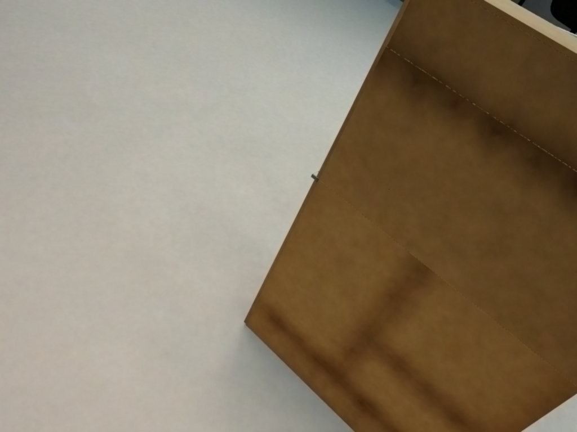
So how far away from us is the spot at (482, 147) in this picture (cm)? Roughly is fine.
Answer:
80 cm
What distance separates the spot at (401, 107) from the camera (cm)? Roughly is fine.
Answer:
86 cm
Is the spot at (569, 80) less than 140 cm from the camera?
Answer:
Yes
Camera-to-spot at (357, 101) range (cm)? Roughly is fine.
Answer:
91 cm
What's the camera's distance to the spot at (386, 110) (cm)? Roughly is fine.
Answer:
88 cm
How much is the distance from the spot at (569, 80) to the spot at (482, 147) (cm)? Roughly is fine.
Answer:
15 cm
